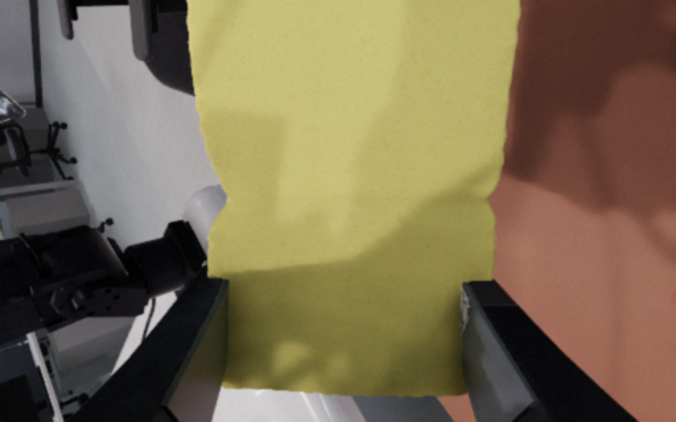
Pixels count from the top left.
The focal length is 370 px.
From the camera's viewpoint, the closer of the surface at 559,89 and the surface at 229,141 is the surface at 229,141.
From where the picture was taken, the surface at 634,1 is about 16 cm away.
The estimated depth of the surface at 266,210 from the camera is 9 cm.
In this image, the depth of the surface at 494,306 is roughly 9 cm.
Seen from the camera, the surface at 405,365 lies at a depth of 10 cm.
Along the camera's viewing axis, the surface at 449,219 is 9 cm out.
